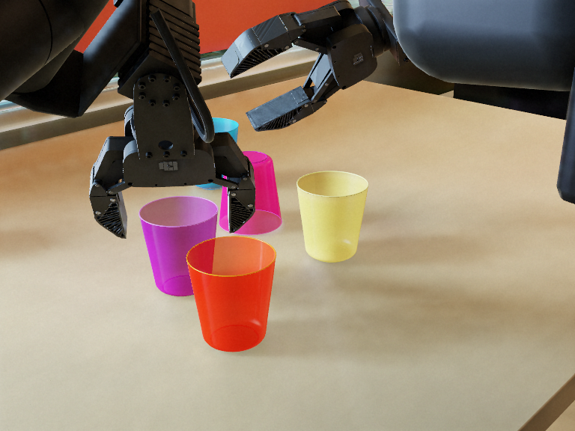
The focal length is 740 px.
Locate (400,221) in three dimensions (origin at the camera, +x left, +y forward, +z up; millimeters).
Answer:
(-139, 911, -7)

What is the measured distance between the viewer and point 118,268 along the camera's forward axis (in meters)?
0.799

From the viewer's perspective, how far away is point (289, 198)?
38.60 inches

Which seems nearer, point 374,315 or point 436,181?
point 374,315

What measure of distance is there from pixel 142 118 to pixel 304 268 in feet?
1.061

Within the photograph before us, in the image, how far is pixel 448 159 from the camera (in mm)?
1123

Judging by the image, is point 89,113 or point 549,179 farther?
point 89,113

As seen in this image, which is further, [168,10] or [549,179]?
[549,179]

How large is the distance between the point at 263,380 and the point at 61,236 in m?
0.379

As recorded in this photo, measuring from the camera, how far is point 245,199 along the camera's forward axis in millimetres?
676

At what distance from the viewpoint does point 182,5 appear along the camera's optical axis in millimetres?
537

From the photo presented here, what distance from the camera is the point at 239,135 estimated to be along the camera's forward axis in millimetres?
1240

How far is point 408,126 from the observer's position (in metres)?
1.288

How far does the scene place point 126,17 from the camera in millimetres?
509

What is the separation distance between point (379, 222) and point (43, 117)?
0.635m

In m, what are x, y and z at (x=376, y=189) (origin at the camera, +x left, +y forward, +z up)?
(-0.122, 1.009, 0.035)

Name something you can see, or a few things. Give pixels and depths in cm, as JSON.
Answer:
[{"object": "orange plastic cup", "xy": [239, 290], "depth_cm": 61.0}, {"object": "yellow plastic cup", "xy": [326, 231], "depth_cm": 78.2}]

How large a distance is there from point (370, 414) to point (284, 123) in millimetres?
370
